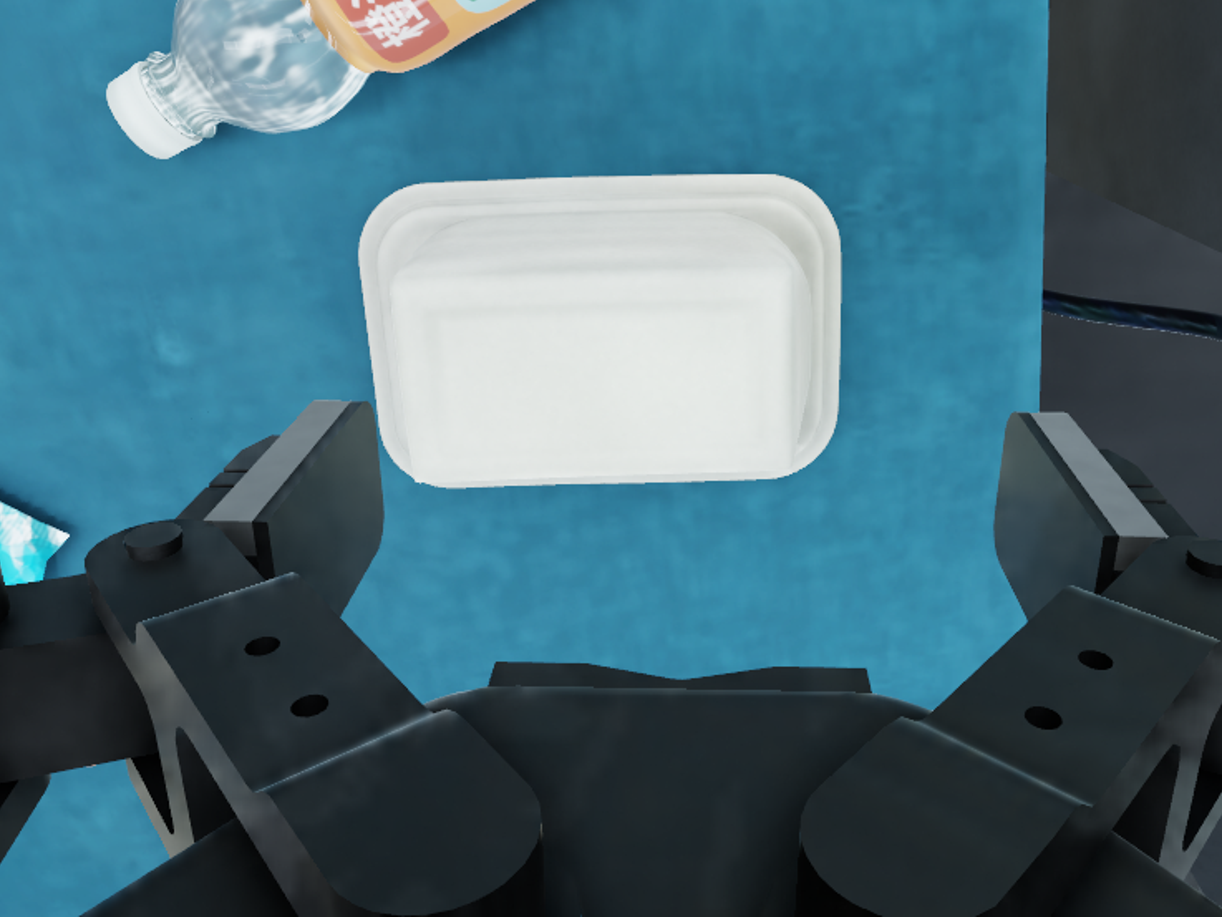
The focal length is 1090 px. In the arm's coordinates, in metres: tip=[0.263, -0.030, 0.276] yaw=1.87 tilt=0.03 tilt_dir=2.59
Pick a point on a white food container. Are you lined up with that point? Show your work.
White food container: pixel (561, 300)
Where the gripper would land: (681, 168)
Offset right in the image ≈ -0.042 m
Offset up in the image ≈ -0.038 m
Image right, in the arm's axes = (cos(yaw), sin(yaw)) = (cos(1.87), sin(1.87)) = (-0.295, 0.956)
Image up, in the arm's axes = (-sin(yaw), cos(yaw)) = (-0.956, -0.295)
Move = offset right * image right + offset up * image up = -0.042 * (-0.295, 0.956) + (-0.038) * (-0.956, -0.295) = (0.049, -0.029) m
Target = tip + move = (0.263, -0.030) + (0.049, -0.029) = (0.312, -0.059) m
Length of the move = sqrt(0.049^2 + (-0.029)^2) = 0.057 m
Lined up (within 0.02 m)? 0.057 >= 0.02, so no
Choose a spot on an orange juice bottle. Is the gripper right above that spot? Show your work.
Orange juice bottle: pixel (272, 25)
Where the gripper would land: (681, 168)
Offset right in the image ≈ -0.128 m
Offset up in the image ≈ 0.051 m
Image right, in the arm's axes = (cos(yaw), sin(yaw)) = (cos(1.87), sin(1.87)) = (-0.295, 0.956)
Image up, in the arm's axes = (-sin(yaw), cos(yaw)) = (-0.956, -0.295)
Move = offset right * image right + offset up * image up = -0.128 * (-0.295, 0.956) + 0.051 * (-0.956, -0.295) = (-0.011, -0.137) m
Target = tip + move = (0.263, -0.030) + (-0.011, -0.137) = (0.252, -0.167) m
Length of the move = sqrt((-0.011)^2 + (-0.137)^2) = 0.137 m
Lined up (within 0.02 m)? 0.137 >= 0.02, so no
